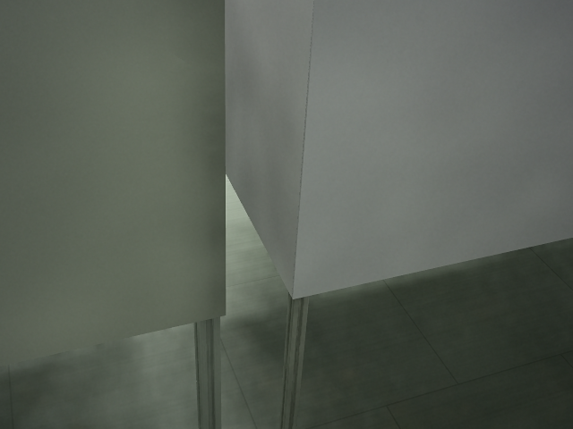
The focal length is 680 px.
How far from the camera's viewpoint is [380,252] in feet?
4.04

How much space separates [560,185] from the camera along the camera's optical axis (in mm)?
1299

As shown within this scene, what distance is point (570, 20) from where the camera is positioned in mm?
1072

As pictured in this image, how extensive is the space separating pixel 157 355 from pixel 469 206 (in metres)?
1.12

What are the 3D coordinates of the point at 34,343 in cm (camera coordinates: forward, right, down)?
(106.4, -39.4, 20.2)

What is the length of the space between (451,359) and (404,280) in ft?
1.19

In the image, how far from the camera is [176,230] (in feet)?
3.40

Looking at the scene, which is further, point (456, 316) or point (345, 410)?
point (456, 316)

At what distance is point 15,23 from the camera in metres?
0.78

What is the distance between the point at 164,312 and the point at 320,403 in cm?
89.5

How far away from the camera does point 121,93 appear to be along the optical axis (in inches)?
34.45

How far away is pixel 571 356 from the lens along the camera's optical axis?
207.7 centimetres

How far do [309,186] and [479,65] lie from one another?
325 millimetres

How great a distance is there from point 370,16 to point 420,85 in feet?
0.51

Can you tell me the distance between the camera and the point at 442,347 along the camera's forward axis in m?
2.08

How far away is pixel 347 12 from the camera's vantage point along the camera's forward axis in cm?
92.7

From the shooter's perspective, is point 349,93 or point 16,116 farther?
point 349,93

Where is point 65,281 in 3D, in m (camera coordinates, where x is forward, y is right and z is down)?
(1.016, -0.329, 0.100)

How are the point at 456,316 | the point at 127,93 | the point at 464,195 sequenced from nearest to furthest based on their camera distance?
the point at 127,93 → the point at 464,195 → the point at 456,316

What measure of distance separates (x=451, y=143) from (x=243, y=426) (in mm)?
1040

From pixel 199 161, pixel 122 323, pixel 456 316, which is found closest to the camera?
pixel 199 161

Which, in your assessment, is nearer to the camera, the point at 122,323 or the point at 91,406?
the point at 122,323

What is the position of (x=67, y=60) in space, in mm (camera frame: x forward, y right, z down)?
(826, -265, -187)
